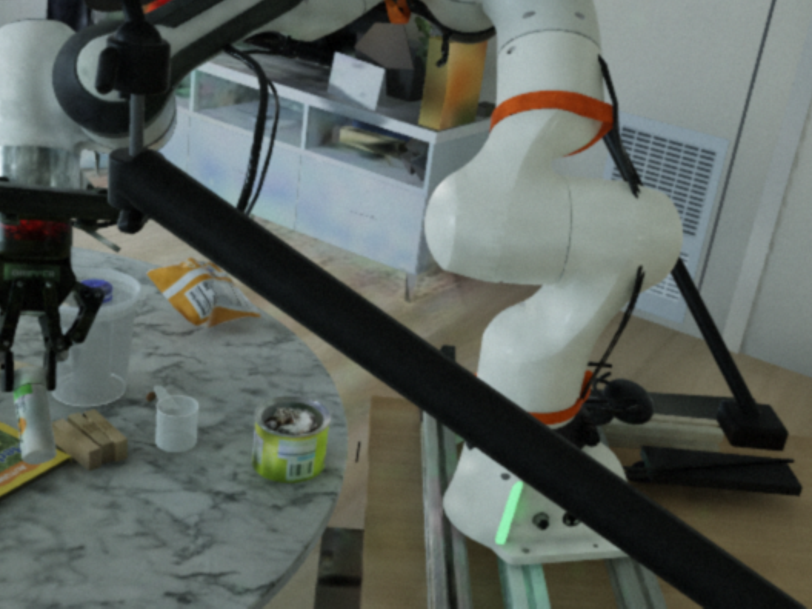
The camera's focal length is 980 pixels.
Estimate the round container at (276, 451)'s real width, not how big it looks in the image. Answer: About 8.1 centimetres across.
